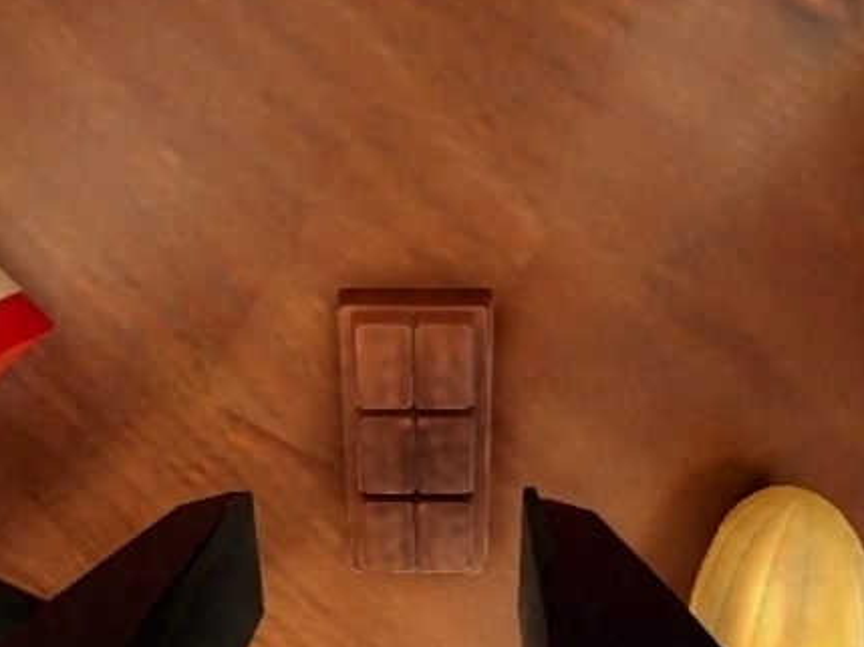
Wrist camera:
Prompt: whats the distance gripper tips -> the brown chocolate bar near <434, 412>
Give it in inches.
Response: ~1.1in.

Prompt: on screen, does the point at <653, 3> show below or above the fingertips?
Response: Above.

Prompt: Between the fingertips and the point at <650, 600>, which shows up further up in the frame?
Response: The fingertips.

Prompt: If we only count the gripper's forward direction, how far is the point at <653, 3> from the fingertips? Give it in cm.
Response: ~3.2cm.

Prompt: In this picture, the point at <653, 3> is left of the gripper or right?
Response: Right.

